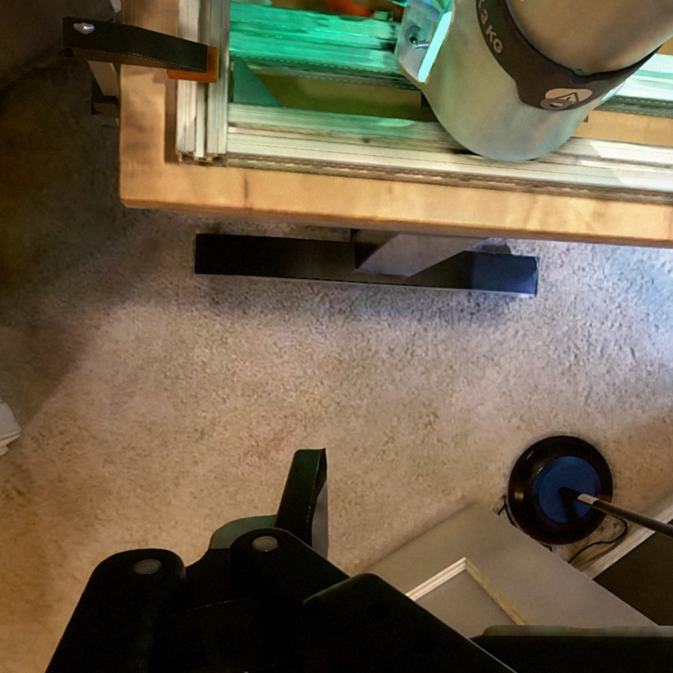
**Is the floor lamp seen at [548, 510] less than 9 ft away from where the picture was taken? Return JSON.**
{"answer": true}

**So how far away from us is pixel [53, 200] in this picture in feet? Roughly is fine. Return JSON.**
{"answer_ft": 4}

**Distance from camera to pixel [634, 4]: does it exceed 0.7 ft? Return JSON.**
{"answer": true}

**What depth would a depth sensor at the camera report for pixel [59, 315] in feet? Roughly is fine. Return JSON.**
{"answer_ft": 4}

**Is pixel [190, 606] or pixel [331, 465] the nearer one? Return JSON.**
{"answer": "pixel [190, 606]"}

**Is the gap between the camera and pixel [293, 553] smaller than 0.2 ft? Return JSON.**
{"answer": false}

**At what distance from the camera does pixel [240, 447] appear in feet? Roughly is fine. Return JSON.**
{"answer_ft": 4}

